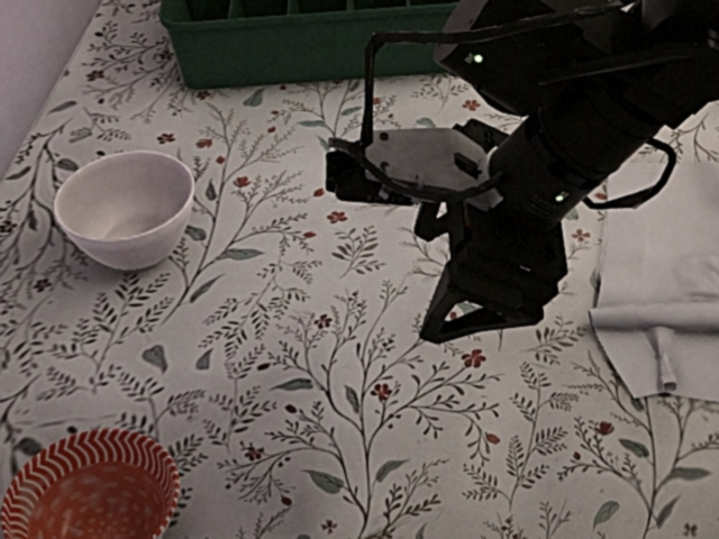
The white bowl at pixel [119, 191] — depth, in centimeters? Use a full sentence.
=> In camera coordinates, the white bowl at pixel [119, 191] has a depth of 112.3 cm.
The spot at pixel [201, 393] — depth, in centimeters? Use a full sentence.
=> In camera coordinates, the spot at pixel [201, 393] has a depth of 98.1 cm.
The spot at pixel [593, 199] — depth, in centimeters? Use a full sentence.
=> In camera coordinates, the spot at pixel [593, 199] has a depth of 110.8 cm.
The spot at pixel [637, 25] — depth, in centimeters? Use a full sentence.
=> In camera coordinates, the spot at pixel [637, 25] has a depth of 69.9 cm.
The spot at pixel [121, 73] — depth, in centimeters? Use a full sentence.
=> In camera coordinates, the spot at pixel [121, 73] has a depth of 132.2 cm.
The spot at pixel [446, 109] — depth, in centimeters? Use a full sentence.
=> In camera coordinates, the spot at pixel [446, 109] has a depth of 122.5 cm.
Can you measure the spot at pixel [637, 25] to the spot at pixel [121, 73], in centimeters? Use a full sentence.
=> The real-world distance between the spot at pixel [637, 25] and the spot at pixel [121, 73] is approximately 74.2 cm.
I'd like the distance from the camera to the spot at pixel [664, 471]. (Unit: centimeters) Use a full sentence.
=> From the lens, the spot at pixel [664, 471] is about 88.8 cm away.
